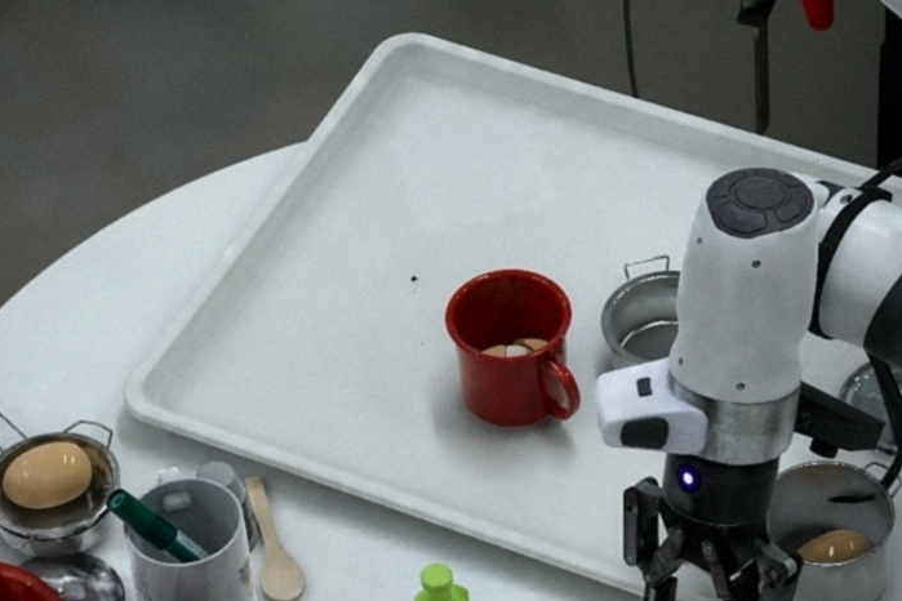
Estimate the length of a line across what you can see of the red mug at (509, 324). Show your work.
Actual size ≈ 11.6 cm
Endpoints: (500, 269), (526, 426)
Size in the image = √((526 − 500)² + (426 − 269)²) = 159 px
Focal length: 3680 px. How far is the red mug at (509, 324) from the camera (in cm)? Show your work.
Distance from the camera = focal length × actual size ÷ size in the image = 3680 × 11.6 ÷ 159 = 268.5 cm
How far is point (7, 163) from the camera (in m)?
3.96
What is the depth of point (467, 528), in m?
2.60
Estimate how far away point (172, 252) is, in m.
2.83
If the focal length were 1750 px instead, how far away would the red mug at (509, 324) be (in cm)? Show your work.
Distance from the camera = focal length × actual size ÷ size in the image = 1750 × 11.6 ÷ 159 = 127.7 cm
